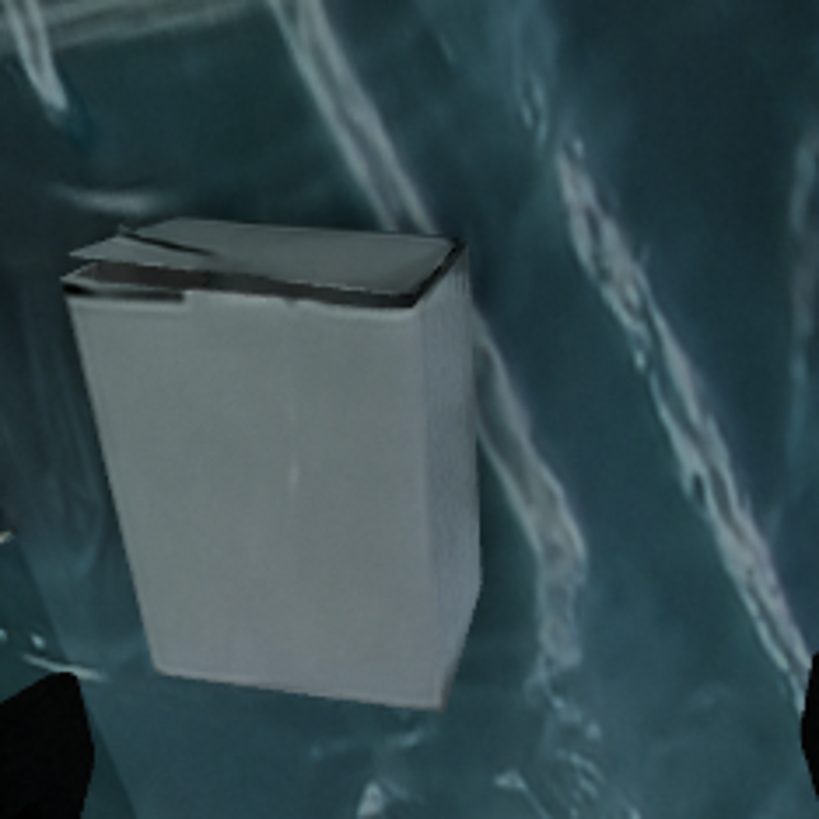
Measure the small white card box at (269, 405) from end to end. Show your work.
Physical span ≈ 12.1 cm
Edge pixels: (263, 224), (280, 689)
Apparent span = √((280 − 263)² + (689 − 224)²) = 465 px
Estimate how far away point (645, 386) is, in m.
0.253
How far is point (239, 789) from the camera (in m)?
0.351
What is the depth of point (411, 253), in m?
0.225
